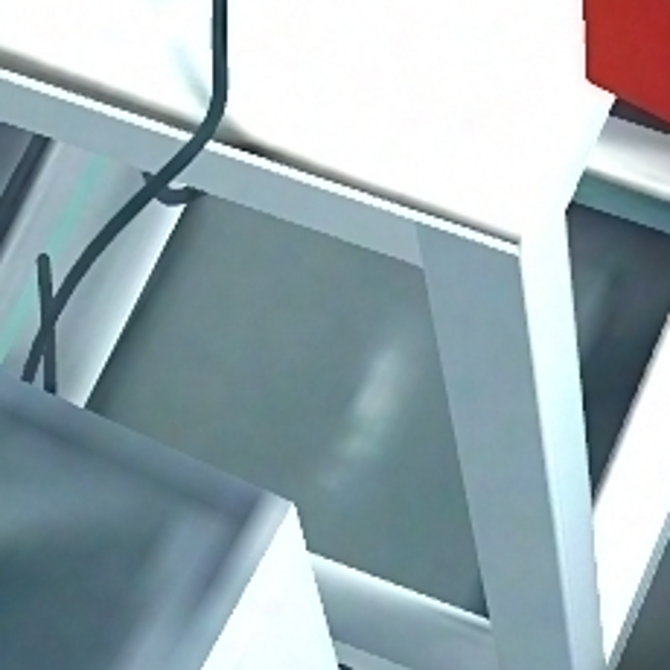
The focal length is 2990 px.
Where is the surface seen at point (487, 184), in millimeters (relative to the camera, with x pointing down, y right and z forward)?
(-53, 54, 1059)

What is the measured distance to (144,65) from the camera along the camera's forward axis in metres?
1.093

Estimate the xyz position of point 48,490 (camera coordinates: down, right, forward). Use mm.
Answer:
(50, -92, 964)

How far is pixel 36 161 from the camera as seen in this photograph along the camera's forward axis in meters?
1.764

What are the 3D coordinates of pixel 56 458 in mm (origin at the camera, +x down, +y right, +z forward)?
(40, -90, 969)

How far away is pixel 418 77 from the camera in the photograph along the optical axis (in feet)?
3.546

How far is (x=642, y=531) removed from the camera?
1.604m

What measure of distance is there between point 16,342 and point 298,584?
71.5 centimetres

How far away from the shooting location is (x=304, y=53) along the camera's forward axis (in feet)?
3.573

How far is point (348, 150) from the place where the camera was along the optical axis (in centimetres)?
107.0

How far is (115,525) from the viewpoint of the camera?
37.68 inches

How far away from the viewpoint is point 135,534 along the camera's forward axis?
3.134 ft

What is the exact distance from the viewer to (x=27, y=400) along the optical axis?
979mm
